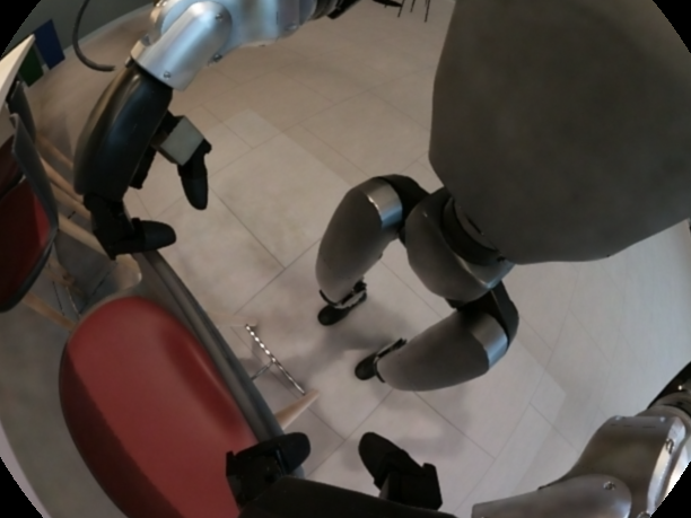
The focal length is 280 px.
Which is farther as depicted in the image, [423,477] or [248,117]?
[248,117]

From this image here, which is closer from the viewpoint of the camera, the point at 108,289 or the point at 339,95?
the point at 108,289

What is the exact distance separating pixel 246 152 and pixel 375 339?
41.19 inches

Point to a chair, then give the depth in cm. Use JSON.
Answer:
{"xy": [35, 231], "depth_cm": 33.8}

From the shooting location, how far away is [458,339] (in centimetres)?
31.2

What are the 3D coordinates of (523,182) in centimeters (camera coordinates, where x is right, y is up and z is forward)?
(10.8, 4.7, 13.9)

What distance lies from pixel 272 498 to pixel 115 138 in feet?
0.609

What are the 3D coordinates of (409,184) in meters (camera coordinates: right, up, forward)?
(0.089, 0.104, 0.370)

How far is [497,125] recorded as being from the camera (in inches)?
5.24

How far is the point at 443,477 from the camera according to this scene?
30.91 inches

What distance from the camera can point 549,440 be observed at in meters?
0.867

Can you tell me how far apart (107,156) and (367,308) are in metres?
0.973

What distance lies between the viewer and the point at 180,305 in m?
0.168

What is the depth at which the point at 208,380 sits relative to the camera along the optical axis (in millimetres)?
295

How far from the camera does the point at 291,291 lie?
1005mm

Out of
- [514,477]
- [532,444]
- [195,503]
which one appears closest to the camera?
[195,503]

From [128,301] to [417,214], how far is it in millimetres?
436

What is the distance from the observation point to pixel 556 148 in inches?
4.17
